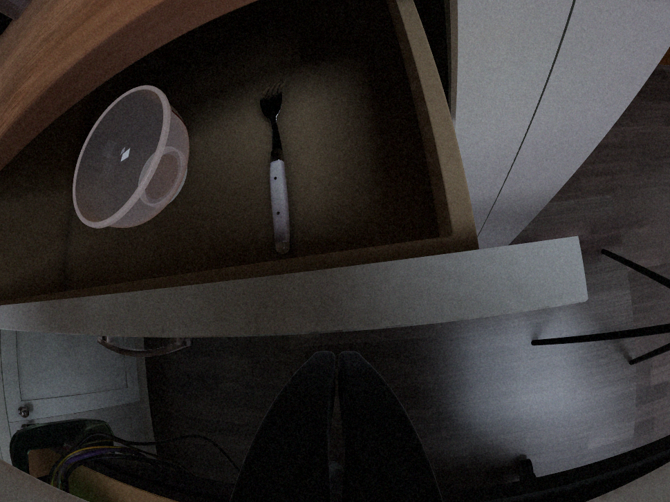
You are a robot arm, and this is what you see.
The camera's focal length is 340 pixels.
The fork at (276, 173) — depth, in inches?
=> 12.1 inches from the camera.
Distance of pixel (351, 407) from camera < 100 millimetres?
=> yep
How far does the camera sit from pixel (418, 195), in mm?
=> I'd estimate 279 millimetres.
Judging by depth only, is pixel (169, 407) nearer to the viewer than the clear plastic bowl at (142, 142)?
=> nope
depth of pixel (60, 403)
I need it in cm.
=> I'd estimate 72.4 centimetres.
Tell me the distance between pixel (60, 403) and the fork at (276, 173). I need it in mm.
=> Around 1022 millimetres.
